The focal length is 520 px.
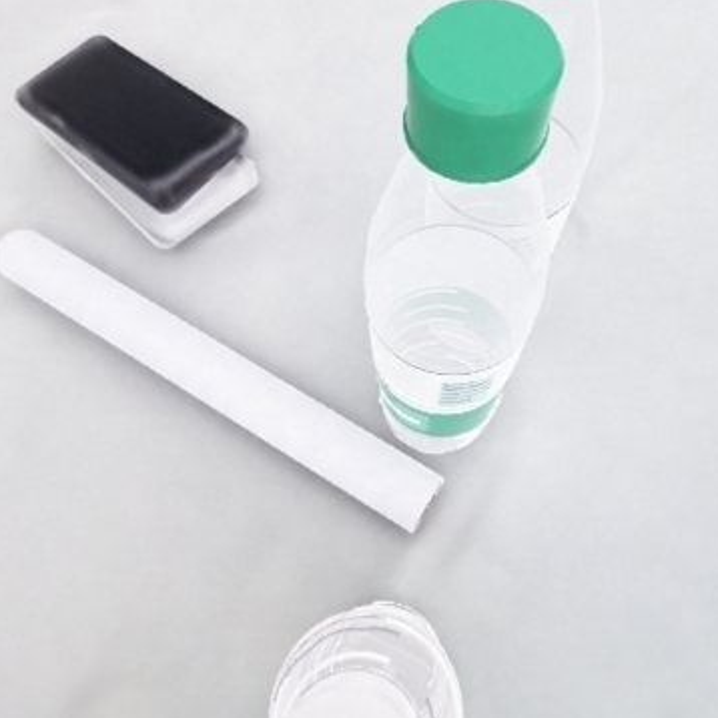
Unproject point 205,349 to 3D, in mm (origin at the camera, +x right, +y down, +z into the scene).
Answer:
(-83, -3, 307)

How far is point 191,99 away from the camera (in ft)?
1.282

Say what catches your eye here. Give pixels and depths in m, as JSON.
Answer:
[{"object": "black phone", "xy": [153, 145], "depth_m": 0.376}, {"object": "green-capped water bottle", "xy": [428, 281], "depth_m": 0.150}, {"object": "long white roll", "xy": [191, 360], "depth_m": 0.303}, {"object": "white power bank", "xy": [235, 175], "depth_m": 0.375}]

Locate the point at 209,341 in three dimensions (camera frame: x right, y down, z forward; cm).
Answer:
(-8.3, -0.8, 31.3)

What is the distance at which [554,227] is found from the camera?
221mm

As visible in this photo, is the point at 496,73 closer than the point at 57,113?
Yes

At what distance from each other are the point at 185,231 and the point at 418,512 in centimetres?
24.5

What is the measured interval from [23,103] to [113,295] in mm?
176

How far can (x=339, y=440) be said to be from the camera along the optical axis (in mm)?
275

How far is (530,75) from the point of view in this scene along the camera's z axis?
0.108 metres

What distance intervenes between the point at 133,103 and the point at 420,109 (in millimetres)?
344

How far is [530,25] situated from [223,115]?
1.016ft

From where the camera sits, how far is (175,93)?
39.4 cm

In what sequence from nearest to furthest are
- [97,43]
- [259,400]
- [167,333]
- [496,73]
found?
[496,73]
[259,400]
[167,333]
[97,43]

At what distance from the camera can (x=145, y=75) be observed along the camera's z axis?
40.4cm

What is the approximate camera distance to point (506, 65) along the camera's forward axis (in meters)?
0.110

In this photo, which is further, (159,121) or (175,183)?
(159,121)

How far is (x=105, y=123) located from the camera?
387mm
